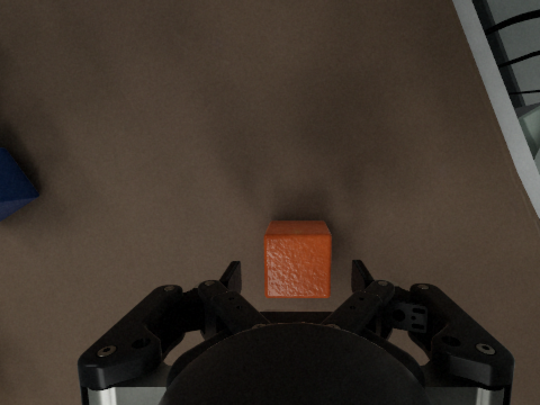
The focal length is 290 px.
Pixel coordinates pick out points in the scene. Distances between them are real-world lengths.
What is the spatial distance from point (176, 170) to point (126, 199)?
5.1cm

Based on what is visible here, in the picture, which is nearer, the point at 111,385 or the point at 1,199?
the point at 111,385

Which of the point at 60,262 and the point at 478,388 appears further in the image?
the point at 60,262

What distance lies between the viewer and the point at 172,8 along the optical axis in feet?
0.772

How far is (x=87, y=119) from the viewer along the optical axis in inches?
10.03

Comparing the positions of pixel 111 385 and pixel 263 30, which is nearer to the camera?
pixel 111 385

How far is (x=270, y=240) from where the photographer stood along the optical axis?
20.4 cm

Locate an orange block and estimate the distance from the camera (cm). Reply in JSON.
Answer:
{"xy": [288, 268], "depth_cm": 20.6}

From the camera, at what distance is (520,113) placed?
45.1 centimetres

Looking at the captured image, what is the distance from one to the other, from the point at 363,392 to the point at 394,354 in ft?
0.177

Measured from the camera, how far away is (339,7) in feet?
0.730

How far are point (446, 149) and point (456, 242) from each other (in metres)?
0.083

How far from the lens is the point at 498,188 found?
0.752 feet

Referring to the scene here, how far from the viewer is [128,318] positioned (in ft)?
0.393

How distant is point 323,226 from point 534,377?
0.851 feet

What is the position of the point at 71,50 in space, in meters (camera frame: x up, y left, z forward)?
(0.123, 0.159, 0.248)

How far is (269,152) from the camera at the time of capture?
0.244 m

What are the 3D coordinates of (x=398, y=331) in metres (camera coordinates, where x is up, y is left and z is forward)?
(-0.120, -0.121, 0.256)
